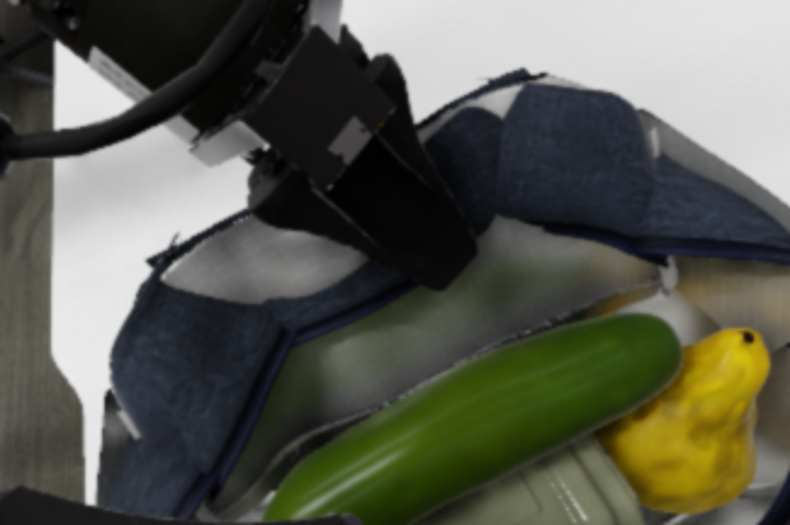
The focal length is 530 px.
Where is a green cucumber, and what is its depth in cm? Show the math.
Position in the image: (409, 463)
Edge pixels: (441, 374), (495, 478)
Span in pixels = √((495 − 441)² + (478 − 374)²) = 117 px
True span ≈ 4.2 cm
Depth = focal length × true span / span in pixels = 530 × 4.2 / 117 = 19.0 cm
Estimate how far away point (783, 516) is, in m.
0.147
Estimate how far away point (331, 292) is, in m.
0.187
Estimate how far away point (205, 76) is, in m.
0.106
